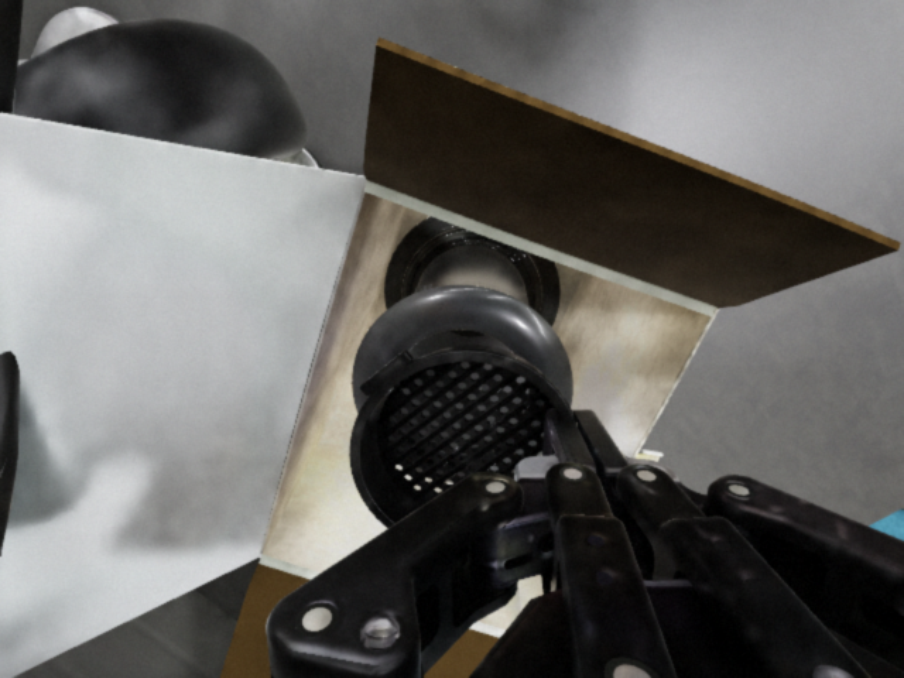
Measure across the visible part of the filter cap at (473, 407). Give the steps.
Real span ≈ 6.6 cm
Endpoints: (348, 458), (548, 378)
Apparent span = √((548 - 348)² + (458 - 378)²) = 215 px
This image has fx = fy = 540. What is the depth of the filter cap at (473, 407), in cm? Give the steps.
Depth = focal length · real span / apparent span = 540 · 6.6 / 215 = 16.6 cm
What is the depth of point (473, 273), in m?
0.24
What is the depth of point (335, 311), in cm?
18.4
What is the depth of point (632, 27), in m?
0.27
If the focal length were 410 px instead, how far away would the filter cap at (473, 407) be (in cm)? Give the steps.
Depth = focal length · real span / apparent span = 410 · 6.6 / 215 = 12.6 cm
